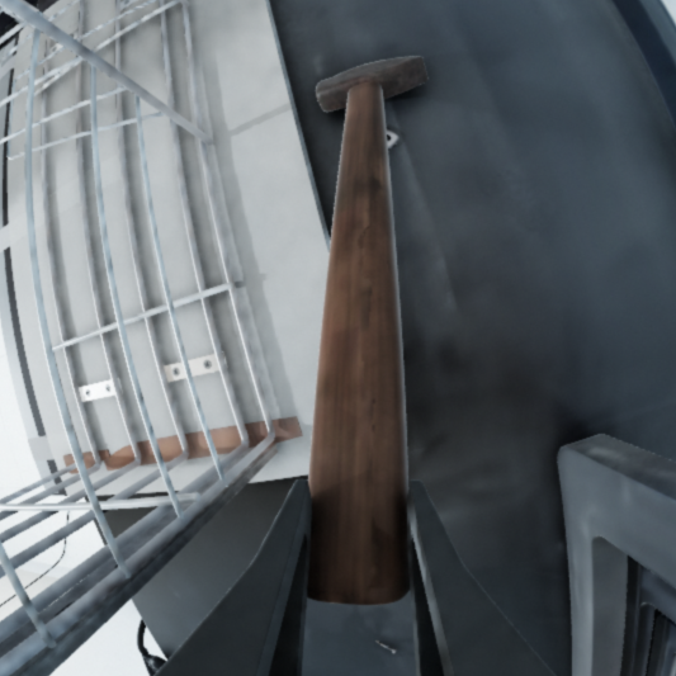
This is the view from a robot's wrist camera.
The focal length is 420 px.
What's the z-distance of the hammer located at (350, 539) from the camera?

In this image, the depth of the hammer located at (350, 539) is roughly 11.0 centimeters.

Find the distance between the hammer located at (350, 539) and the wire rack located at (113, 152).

The direct distance between the hammer located at (350, 539) and the wire rack located at (113, 152) works out to 33.1 centimeters.

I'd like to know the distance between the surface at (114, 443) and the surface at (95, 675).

From the surface at (114, 443) to the surface at (95, 675) it is 117.7 centimeters.

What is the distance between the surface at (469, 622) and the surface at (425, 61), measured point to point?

Straight-line distance, the surface at (469, 622) to the surface at (425, 61): 31.7 centimeters.

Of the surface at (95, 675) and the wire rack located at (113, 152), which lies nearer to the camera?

Of the surface at (95, 675) and the wire rack located at (113, 152), the one in front from the camera's view is the wire rack located at (113, 152).

